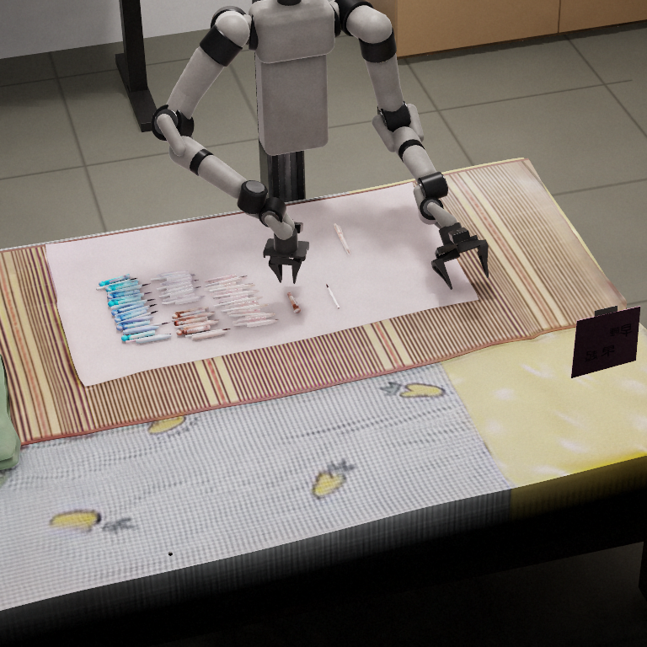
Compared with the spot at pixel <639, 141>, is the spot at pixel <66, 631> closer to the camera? yes
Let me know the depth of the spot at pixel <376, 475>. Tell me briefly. About 3.86 metres.
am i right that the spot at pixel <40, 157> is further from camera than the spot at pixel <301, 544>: yes
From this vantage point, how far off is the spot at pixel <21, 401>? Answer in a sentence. I'd say 4.09 metres.
